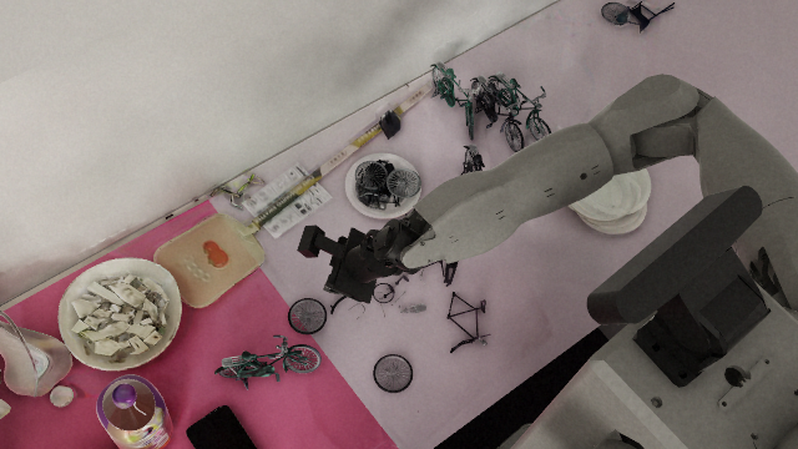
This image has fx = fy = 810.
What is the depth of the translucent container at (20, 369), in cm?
127.8
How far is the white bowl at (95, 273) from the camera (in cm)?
133.3
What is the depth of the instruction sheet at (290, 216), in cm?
158.5
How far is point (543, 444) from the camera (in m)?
0.932
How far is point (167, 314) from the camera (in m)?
1.428
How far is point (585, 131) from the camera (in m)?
1.157
